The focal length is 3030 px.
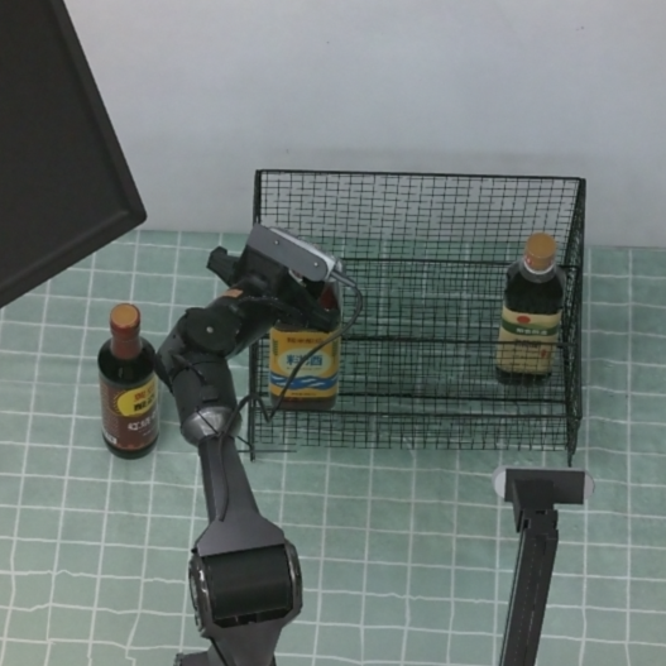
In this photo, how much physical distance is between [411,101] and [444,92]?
39mm

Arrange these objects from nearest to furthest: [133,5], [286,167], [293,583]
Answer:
1. [293,583]
2. [133,5]
3. [286,167]

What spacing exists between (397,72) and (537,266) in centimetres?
26.6

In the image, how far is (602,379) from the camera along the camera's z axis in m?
3.38

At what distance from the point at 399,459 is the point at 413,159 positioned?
1.092 feet

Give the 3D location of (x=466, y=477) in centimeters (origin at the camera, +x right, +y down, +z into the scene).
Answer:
(14.7, 15.8, 331.4)

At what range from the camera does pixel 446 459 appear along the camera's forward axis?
332.5 centimetres

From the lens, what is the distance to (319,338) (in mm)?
3110

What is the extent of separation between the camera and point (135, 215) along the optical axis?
2.18 metres

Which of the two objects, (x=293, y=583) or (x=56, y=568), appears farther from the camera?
(x=56, y=568)

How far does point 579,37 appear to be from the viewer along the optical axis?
124.80 inches

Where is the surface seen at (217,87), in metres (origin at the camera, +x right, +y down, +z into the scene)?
(-0.124, -0.264, 3.254)

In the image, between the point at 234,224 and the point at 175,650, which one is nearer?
the point at 175,650

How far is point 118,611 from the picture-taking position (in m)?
3.21

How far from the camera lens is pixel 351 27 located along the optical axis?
10.378ft

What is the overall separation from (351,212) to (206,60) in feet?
1.04

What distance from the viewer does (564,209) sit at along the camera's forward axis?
11.255ft
